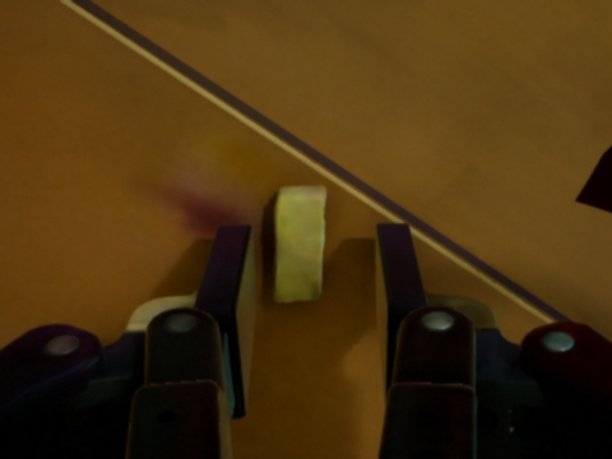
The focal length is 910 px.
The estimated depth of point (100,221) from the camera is 0.20 m.
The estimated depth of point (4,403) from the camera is 0.13 m.
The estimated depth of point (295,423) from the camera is 0.22 m.
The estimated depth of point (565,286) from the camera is 0.20 m.
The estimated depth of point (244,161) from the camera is 0.19 m.
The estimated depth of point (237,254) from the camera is 0.17 m.
